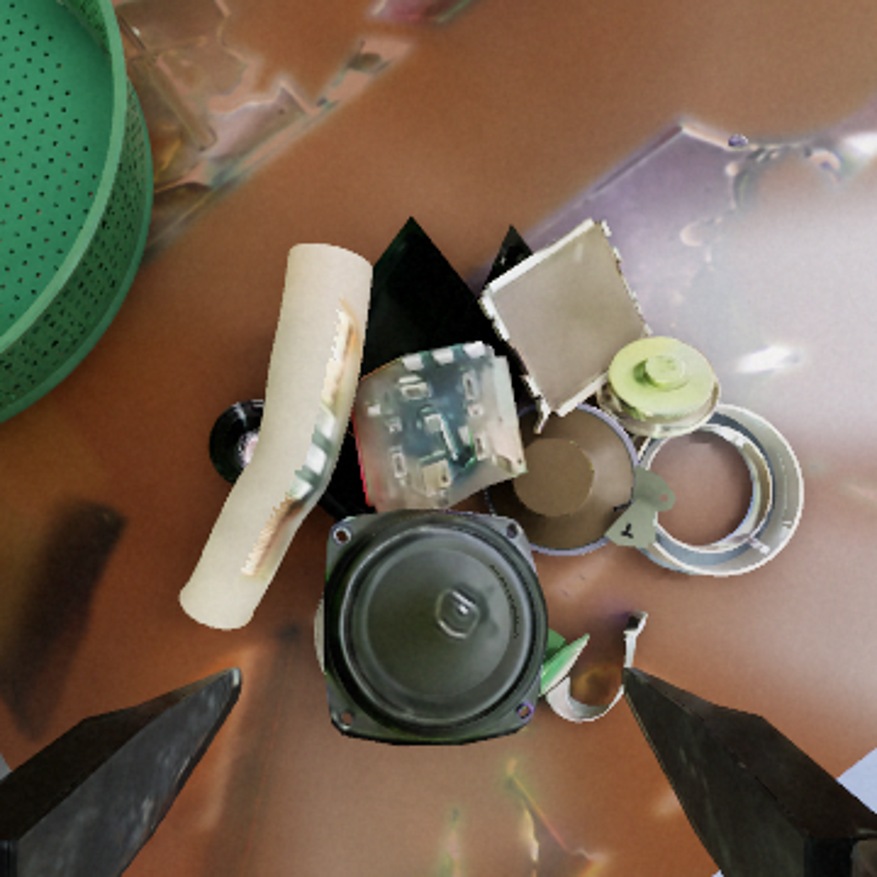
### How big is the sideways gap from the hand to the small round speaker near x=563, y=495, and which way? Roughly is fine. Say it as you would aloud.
Right two inches.

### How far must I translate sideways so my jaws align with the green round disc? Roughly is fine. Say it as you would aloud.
Right four inches.

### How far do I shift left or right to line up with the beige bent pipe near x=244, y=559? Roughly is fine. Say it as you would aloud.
Left three inches.

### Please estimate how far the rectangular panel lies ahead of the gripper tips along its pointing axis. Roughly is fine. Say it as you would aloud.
Three inches.

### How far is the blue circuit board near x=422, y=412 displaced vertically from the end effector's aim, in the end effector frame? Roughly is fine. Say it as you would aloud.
Up three inches.

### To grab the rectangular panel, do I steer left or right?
Right.

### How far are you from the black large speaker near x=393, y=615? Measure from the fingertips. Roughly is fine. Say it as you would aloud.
Two inches.

